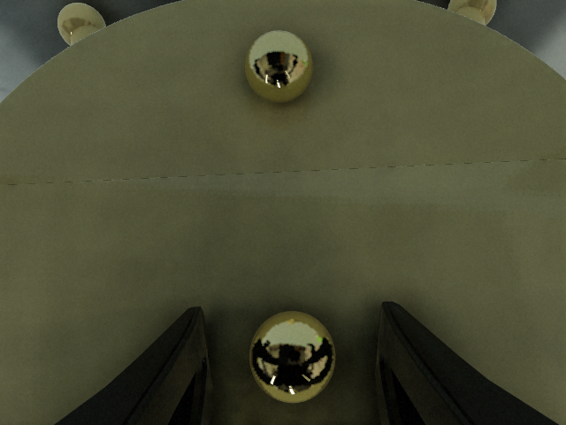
**What's the range from the camera to the point at (267, 117)? Roughly is fine.**
Close to 12 cm.

**Looking at this photo, what's the depth of the point at (503, 344)? Roughly is fine.**
Roughly 10 cm.

**what depth is the point at (192, 3) at
Roughly is fine.**
The point at (192, 3) sits about 14 cm away.

**Which is the closer of the two, the point at (398, 385) or the point at (30, 71)?**
The point at (398, 385) is closest.

